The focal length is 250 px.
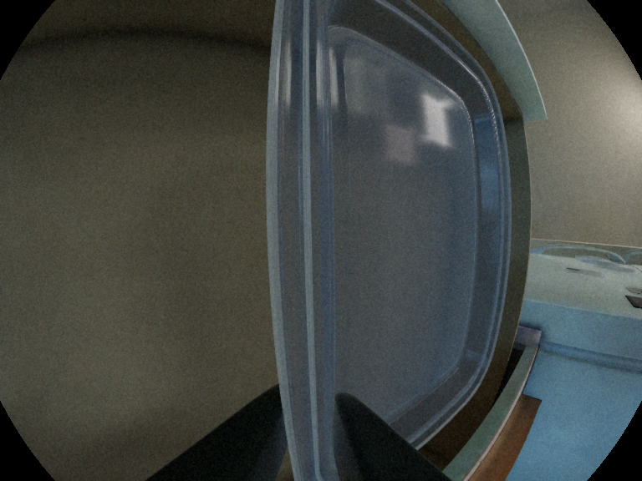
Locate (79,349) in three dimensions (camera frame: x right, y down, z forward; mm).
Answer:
(-133, 60, 80)

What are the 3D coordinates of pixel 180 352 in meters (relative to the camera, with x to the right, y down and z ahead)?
(-0.080, 0.064, 0.116)

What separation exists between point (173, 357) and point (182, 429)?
6.0 cm

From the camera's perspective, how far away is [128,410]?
0.093 m

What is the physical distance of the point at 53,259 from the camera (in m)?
0.072

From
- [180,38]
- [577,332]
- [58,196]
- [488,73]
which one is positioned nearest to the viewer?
[58,196]

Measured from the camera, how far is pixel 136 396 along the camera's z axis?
9.8 cm

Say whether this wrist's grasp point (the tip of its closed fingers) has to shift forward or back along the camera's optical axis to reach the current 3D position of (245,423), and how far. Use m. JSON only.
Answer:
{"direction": "back", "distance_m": 0.021}

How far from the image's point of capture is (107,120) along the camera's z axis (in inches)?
3.27

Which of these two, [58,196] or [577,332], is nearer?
[58,196]

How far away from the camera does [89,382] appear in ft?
0.263

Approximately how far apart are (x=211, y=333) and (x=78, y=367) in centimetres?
9.1

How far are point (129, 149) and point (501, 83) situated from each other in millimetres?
260

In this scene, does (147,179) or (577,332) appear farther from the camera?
(577,332)

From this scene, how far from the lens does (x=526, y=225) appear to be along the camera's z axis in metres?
0.193

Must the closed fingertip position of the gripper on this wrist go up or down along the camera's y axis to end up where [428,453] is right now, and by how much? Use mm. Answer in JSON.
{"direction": "down", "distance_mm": 294}

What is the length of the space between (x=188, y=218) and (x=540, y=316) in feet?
1.204

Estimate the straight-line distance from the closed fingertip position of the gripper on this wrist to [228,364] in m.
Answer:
0.094

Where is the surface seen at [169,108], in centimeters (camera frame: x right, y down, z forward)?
(-8.2, -7.1, 10.2)

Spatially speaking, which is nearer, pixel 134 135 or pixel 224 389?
pixel 134 135

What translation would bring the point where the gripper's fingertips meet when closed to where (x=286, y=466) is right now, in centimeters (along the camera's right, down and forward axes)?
(-3.0, 16.1, 10.1)

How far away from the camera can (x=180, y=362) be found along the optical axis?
115 mm

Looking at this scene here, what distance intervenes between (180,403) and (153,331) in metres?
0.053

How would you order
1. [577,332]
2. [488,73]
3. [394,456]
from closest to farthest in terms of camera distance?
[394,456] < [488,73] < [577,332]

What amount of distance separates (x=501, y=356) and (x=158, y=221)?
0.341 m

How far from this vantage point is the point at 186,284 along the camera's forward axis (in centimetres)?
11.7

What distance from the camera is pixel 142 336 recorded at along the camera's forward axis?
103 millimetres
